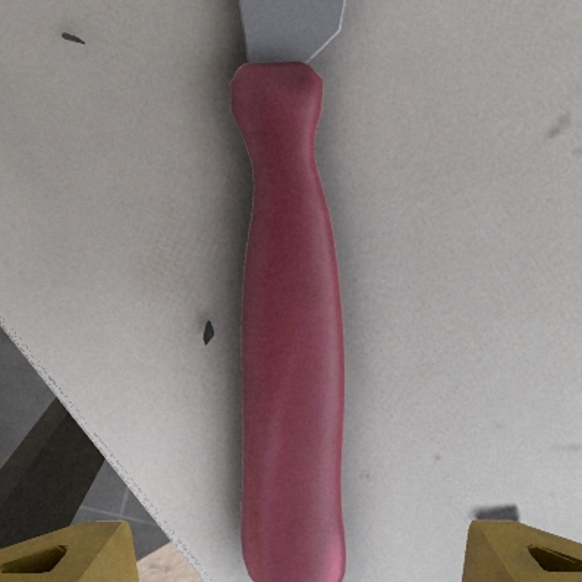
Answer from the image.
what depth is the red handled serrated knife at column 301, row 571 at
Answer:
6.1 in.
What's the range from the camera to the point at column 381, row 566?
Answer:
6.5 in.
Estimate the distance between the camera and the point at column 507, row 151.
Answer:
5.4 in.
